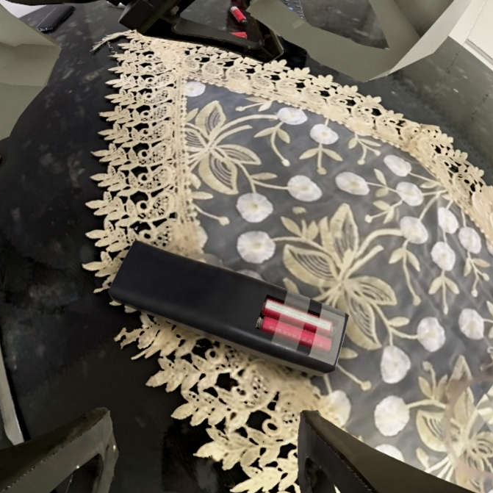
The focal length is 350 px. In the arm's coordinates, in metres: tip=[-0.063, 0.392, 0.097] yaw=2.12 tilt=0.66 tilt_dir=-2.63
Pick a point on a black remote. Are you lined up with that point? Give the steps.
Black remote: pixel (139, 278)
Where the gripper would land if lowered vertically: (208, 422)
Gap right in the picture ≈ -0.044 m
Gap up in the picture ≈ 0.087 m
Picture right, in the arm's axes = (cos(yaw), sin(yaw)) = (cos(2.12), sin(2.12)) = (-0.522, 0.853)
Picture up, in the arm's axes = (-sin(yaw), cos(yaw)) = (-0.853, -0.522)
Move = gap right × picture right + gap up × picture up = -0.044 × (-0.522, 0.853) + 0.087 × (-0.853, -0.522) = (-0.051, -0.083) m
New position = tip + move = (-0.063, 0.392) + (-0.051, -0.083) = (-0.114, 0.309) m
Distance to move = √((-0.051)² + (-0.083)²) = 0.097 m
Lined up (within 0.02 m)? 0.097 ≥ 0.02, so no
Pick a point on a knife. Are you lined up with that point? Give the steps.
Knife: pixel (1, 381)
Where the gripper would land if lowered vertically: (208, 422)
Gap right in the picture ≈ -0.144 m
Gap up in the picture ≈ 0.016 m
Picture right, in the arm's axes = (cos(yaw), sin(yaw)) = (cos(2.12), sin(2.12)) = (-0.522, 0.853)
Picture up, in the arm's axes = (-sin(yaw), cos(yaw)) = (-0.853, -0.522)
Move = gap right × picture right + gap up × picture up = -0.144 × (-0.522, 0.853) + 0.016 × (-0.853, -0.522) = (0.062, -0.131) m
New position = tip + move = (-0.063, 0.392) + (0.062, -0.131) = (-0.001, 0.261) m
Distance to move = √(0.062² + (-0.131)²) = 0.145 m
Lined up (within 0.02 m)? 0.145 ≥ 0.02, so no
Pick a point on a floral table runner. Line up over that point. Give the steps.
Floral table runner: pixel (471, 399)
Where the gripper would land if lowered vertically: (208, 422)
Gap right in the picture ≈ 0.195 m
Gap up in the picture ≈ -0.001 m
Picture right, in the arm's axes = (cos(yaw), sin(yaw)) = (cos(2.12), sin(2.12)) = (-0.522, 0.853)
Picture up, in the arm's axes = (-sin(yaw), cos(yaw)) = (-0.853, -0.522)
Move = gap right × picture right + gap up × picture up = 0.195 × (-0.522, 0.853) + (-0.001) × (-0.853, -0.522) = (-0.101, 0.167) m
New position = tip + move = (-0.063, 0.392) + (-0.101, 0.167) = (-0.164, 0.559) m
Distance to move = √((-0.101)² + 0.167²) = 0.195 m
Lined up already (within 0.02 m)? 0.195 ≥ 0.02, so no
